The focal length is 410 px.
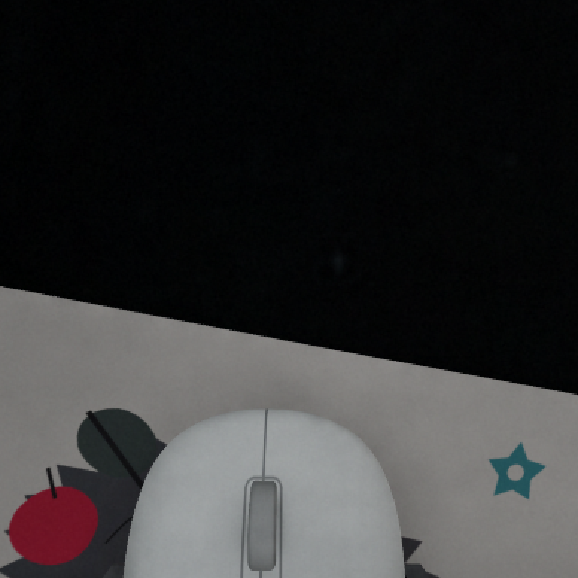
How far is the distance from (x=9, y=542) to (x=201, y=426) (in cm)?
11.0

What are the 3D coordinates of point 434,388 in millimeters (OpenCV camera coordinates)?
(52, 36, 146)

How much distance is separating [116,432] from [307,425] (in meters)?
0.087

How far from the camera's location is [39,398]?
0.471 feet

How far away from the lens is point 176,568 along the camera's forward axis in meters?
0.072

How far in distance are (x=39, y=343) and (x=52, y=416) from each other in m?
0.027

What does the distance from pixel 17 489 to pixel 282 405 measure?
0.327ft

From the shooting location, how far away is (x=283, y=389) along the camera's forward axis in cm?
14.5

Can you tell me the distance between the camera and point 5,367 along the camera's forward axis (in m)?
0.145

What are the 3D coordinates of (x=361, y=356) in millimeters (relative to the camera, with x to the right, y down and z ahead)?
(26, 25, 146)

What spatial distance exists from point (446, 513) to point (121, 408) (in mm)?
123

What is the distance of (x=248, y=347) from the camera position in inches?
5.76

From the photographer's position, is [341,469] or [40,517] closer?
[341,469]

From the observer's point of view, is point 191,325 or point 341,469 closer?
point 341,469

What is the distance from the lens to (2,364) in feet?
0.475

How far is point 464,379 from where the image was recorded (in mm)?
146

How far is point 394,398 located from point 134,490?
0.099 meters

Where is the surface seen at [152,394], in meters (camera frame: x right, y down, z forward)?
(-0.049, 0.038, 0.144)

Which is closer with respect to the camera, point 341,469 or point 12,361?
point 341,469

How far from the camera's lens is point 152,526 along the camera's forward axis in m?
0.077

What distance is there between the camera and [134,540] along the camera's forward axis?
78mm
